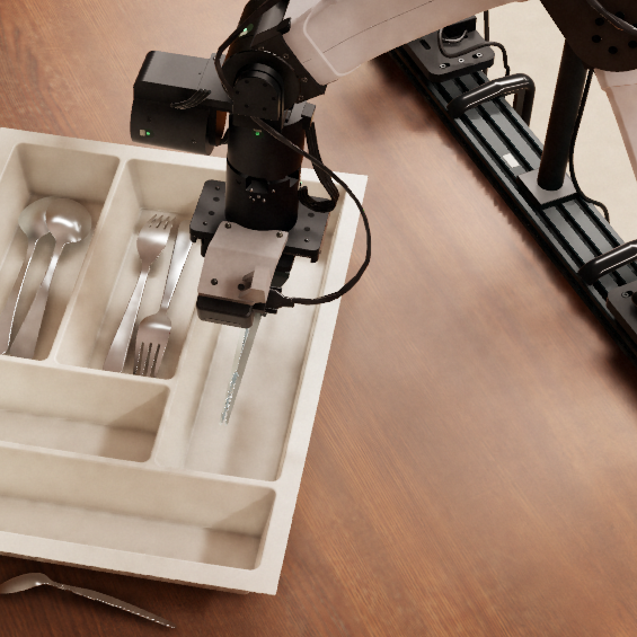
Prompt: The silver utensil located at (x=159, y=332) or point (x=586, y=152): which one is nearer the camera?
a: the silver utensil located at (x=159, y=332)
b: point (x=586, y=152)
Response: a

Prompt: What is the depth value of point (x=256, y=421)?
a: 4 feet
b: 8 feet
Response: a

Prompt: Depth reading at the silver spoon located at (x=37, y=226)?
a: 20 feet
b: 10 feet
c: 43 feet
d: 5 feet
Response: d

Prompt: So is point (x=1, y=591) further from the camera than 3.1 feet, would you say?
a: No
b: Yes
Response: b

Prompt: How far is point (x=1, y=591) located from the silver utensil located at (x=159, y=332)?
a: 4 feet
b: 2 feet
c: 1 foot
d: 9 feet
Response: c

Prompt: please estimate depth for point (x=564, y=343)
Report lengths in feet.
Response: 5 feet.

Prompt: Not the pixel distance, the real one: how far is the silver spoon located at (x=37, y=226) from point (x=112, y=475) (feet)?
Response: 1 foot.

